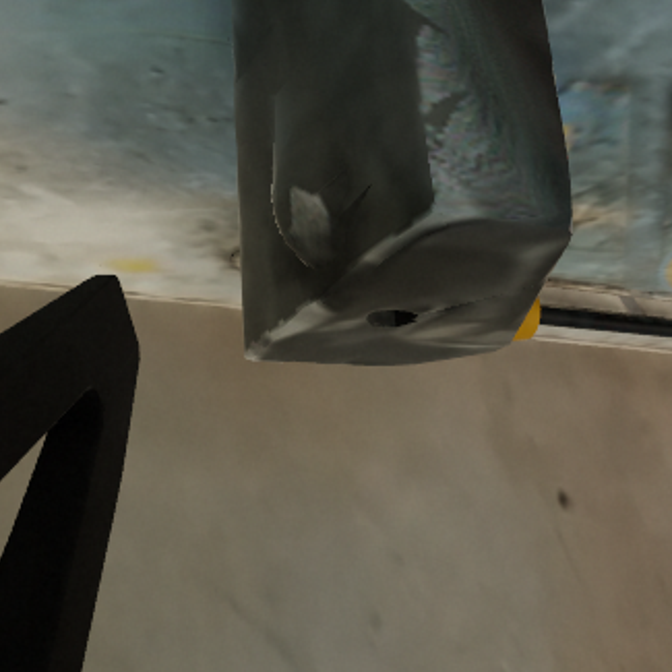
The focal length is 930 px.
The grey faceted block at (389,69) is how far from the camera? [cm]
13.1 cm.
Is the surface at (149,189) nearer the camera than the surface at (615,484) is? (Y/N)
Y.
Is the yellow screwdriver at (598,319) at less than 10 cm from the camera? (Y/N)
N.
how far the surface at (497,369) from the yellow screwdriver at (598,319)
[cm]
5.5 cm.
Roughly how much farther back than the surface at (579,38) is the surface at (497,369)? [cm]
17.6 cm.
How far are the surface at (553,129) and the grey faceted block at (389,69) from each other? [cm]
2.5 cm.
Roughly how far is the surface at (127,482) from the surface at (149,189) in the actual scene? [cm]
10.6 cm.
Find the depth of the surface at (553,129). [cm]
13.2 cm.
